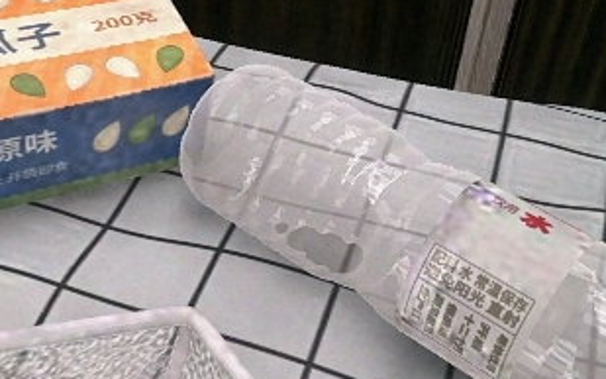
From the camera's viewpoint, the farther of the point at (83,175) and the point at (495,87) is the point at (495,87).
The camera is separated from the clear plastic bottle at (563,301) by 11.8 inches.
The point at (483,258) has a depth from the camera of 12.2 inches.
The Euclidean distance from the clear plastic bottle at (563,301) to the point at (508,195) measures 1.8 inches.
From the viewpoint, the point at (434,50) is farther than the point at (10,162) by approximately 28.4 inches.
The distance of the point at (83,175) from the point at (434,50) is about 29.7 inches.
